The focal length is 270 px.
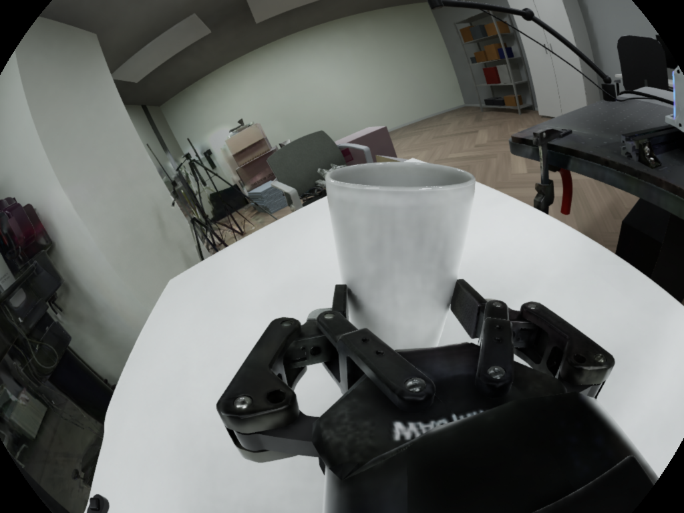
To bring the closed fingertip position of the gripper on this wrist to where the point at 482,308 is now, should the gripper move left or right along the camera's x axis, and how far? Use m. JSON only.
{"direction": "right", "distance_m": 0.035}

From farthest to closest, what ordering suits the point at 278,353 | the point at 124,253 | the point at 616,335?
the point at 124,253 > the point at 616,335 > the point at 278,353

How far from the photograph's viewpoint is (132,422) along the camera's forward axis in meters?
0.263

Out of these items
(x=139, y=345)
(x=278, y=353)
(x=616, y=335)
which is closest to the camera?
(x=278, y=353)

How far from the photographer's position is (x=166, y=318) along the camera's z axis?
19.45 inches

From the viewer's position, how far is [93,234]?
0.885 metres

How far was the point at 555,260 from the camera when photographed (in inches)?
8.87

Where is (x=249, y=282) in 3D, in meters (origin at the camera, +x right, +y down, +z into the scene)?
(-0.169, 0.048, 0.465)

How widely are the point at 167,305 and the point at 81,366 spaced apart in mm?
906

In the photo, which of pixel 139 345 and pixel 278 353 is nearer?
pixel 278 353

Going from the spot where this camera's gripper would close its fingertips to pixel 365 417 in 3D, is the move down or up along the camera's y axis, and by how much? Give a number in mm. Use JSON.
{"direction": "down", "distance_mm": 21}

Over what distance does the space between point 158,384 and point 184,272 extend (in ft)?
1.443

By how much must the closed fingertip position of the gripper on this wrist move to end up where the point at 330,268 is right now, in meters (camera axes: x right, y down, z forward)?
(-0.053, -0.005, 0.227)

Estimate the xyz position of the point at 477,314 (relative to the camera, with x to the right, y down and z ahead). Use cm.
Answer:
(6.9, 3.0, 12.2)

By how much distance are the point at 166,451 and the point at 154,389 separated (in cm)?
13.6

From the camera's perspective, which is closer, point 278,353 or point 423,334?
point 278,353

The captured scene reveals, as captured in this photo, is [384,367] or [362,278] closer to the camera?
[384,367]

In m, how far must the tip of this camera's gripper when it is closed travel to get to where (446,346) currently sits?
0.076

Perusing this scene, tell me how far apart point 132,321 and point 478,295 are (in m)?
1.598

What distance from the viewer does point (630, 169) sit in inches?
6.97

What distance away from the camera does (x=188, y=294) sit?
0.548 m

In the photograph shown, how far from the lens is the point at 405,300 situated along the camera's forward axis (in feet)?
0.445

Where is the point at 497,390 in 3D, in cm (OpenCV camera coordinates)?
(4.4, 3.8, 6.0)

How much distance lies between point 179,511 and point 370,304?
290 mm

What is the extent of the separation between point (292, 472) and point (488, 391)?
0.193 meters

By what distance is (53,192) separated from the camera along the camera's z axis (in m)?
0.699

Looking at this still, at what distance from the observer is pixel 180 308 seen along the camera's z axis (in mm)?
503
